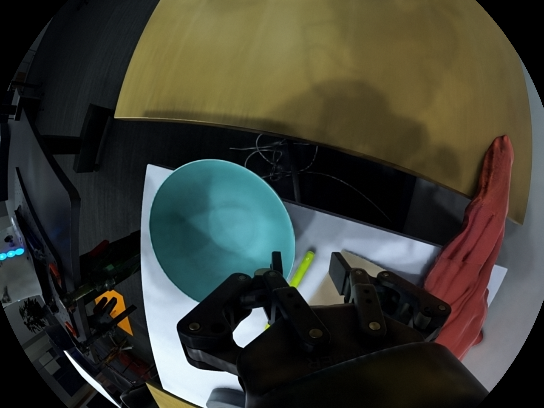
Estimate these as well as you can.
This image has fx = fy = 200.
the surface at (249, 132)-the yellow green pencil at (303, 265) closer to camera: the yellow green pencil at (303, 265)
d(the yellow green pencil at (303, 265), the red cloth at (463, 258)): 22.3 cm
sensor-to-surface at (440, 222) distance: 54.1 cm
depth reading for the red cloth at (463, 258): 16.6 cm
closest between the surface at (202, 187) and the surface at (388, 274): the surface at (388, 274)
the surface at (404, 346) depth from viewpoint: 3.2 cm
